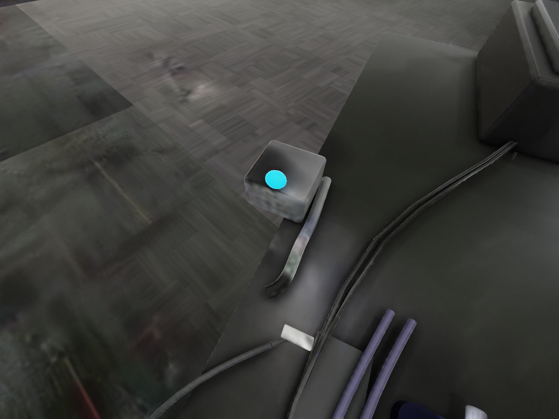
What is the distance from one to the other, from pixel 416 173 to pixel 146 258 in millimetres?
1048

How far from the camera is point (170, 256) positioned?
40.29 inches

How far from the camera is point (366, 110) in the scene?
0.39m

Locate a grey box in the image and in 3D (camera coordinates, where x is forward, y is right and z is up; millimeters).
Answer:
(290, 175), at (248, 11, 35)

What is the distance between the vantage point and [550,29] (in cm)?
32.7

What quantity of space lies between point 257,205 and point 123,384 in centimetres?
89.6

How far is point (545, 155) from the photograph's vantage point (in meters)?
0.33

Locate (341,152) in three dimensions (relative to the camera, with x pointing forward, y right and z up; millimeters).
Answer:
(335, 87, 79)

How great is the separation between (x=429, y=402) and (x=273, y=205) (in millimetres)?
209

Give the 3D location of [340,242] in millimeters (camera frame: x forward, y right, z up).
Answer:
(259, 66, -35)

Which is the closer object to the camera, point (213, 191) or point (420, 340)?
point (420, 340)

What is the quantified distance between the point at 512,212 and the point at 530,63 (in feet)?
0.64

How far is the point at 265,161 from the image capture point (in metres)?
0.26

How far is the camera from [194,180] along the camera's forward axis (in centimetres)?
126.1

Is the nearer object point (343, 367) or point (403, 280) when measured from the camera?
point (343, 367)

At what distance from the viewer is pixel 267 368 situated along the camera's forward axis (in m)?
0.19

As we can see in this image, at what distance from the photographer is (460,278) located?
24.1 centimetres
